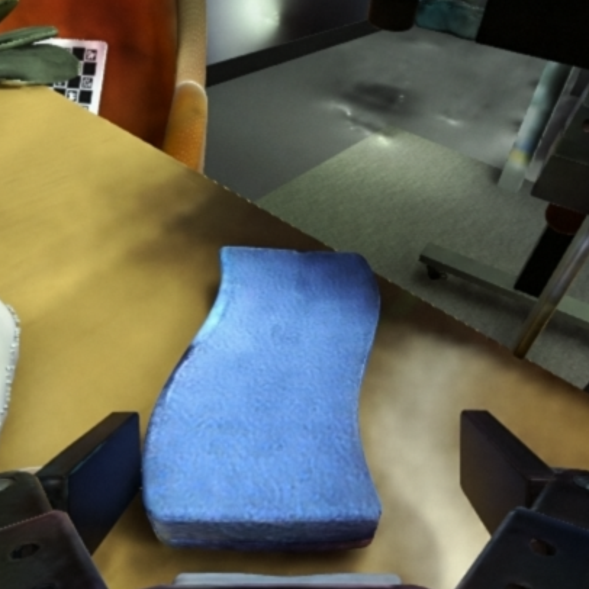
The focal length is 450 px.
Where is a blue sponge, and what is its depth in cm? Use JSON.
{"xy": [211, 449], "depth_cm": 12.4}
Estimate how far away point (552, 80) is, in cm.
144.6
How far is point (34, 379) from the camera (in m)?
0.159
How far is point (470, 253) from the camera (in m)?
1.423
